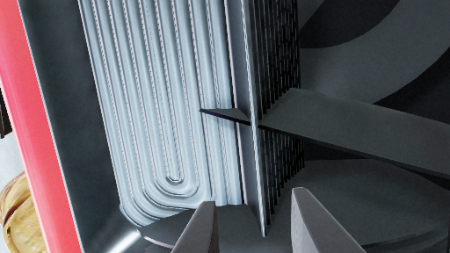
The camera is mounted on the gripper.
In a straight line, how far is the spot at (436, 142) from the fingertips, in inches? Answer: 4.4 in.
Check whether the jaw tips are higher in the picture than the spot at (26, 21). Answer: No.
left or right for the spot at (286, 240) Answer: Right.
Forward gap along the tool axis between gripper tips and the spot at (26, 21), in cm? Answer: 12.1 cm.
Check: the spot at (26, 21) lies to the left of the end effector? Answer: Yes.
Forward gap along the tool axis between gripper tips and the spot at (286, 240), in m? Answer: 0.067 m.
